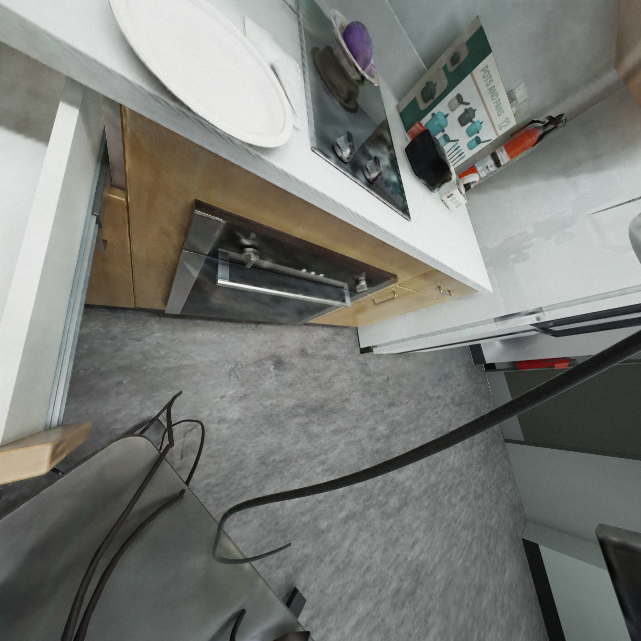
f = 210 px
**Estimate the distance that separates the cupboard door at (386,309) and the black container at (426,153). In millimetres, please. Reply in plain English.**
Close to 667 mm.

**how far between the paper plate at (231,87) and the oven door at (288,301)
In millimetres, please. Reply in plain English.**
Estimated: 572 mm.

**If I drew a straight line from point (448,226) to point (114,270), how long would it be, in millimetres? Reply in plain English.**
About 1013 mm apart.

**quick q: point (112,227) under 900 mm from the cam?**
Yes

**How far away does the oven door at (288,301) sit from the point where this was shot, in millimetres? Reply in plain English.**
Looks like 787 mm.

